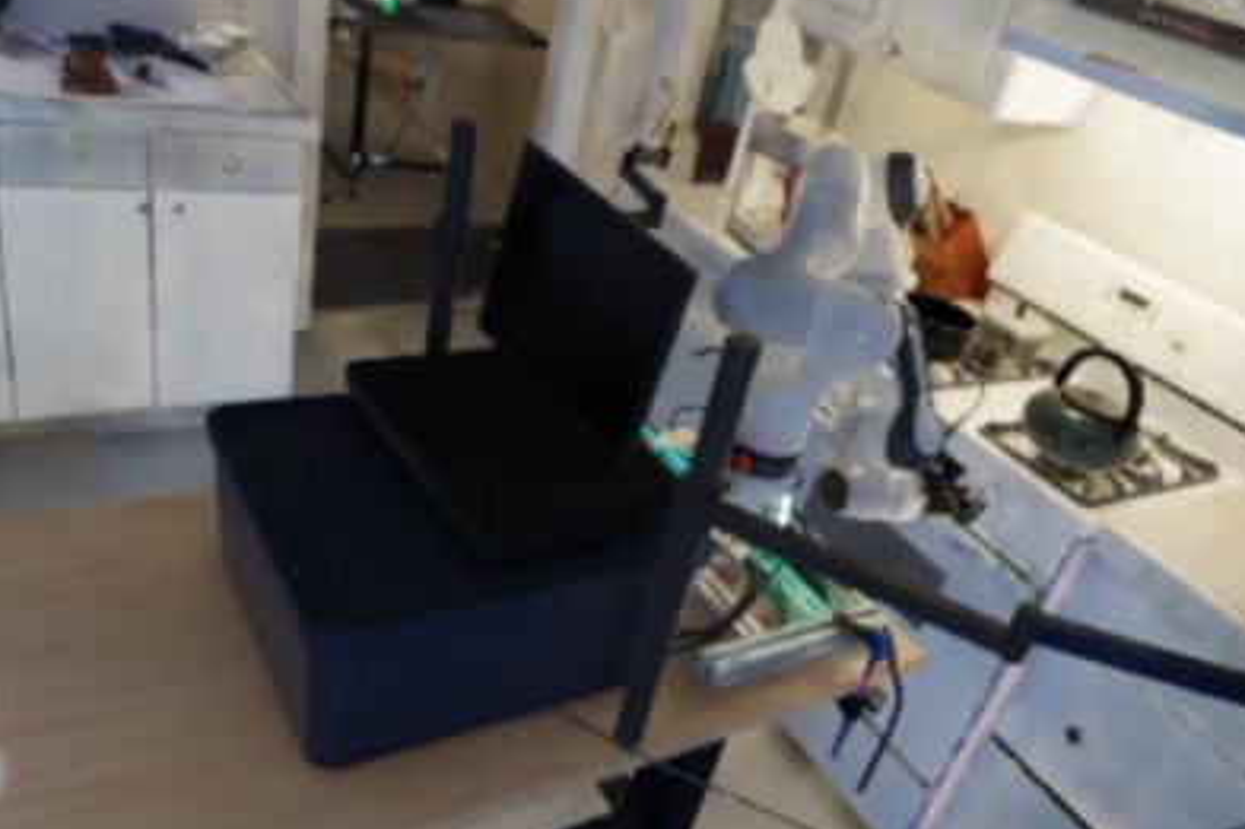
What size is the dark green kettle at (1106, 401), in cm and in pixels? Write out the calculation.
Real size ≈ 20.9 cm
Edges: (1052, 460), (1137, 368)
Size in the image = sqrt((1137 - 1052)^2 + (460 - 368)^2) = 125 px
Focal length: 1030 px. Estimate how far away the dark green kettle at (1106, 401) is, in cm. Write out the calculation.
Distance from the camera = focal length * real size / size in the image = 1030 * 20.9 / 125 = 172.2 cm
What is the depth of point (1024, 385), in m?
2.210
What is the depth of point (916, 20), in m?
2.335
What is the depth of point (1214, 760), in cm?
163.9
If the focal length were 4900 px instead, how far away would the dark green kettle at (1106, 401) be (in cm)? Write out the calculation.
Distance from the camera = focal length * real size / size in the image = 4900 * 20.9 / 125 = 819.3 cm
